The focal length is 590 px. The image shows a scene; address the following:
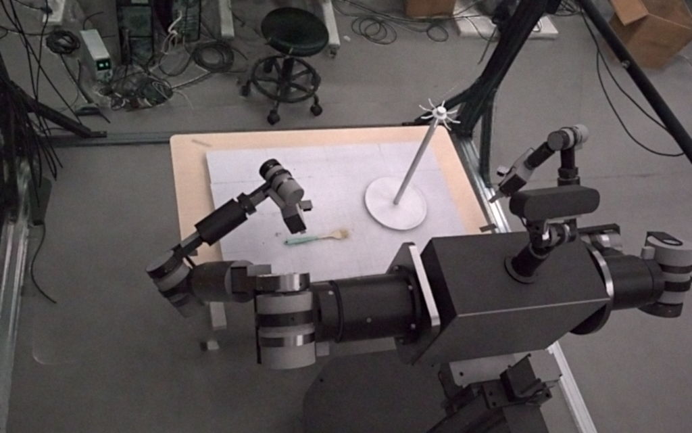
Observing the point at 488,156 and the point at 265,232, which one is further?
the point at 488,156

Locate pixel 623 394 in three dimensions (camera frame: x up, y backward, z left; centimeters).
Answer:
(-73.2, -242.4, -114.5)

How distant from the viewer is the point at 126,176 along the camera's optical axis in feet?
8.095

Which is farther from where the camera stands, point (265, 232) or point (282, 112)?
point (282, 112)

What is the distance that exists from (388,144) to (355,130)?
0.435ft

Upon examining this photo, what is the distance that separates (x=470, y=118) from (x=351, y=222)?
56.05 inches

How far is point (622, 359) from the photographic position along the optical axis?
99.20 inches

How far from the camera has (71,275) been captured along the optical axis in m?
2.171

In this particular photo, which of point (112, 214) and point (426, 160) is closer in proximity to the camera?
point (426, 160)

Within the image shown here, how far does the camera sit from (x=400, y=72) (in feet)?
10.690

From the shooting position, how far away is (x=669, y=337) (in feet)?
8.678

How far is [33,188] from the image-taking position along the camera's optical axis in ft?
7.523

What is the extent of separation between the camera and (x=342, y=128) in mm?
2884

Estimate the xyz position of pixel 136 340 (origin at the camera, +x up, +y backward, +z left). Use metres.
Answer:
(-0.442, -2.091, 0.745)

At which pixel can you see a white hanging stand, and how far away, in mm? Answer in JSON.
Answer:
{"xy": [386, 199], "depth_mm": 1888}

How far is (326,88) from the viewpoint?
10.000ft

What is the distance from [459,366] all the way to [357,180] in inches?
32.41

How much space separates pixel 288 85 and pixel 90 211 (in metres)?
1.083

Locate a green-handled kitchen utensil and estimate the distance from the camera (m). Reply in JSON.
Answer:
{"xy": [336, 233], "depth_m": 1.774}
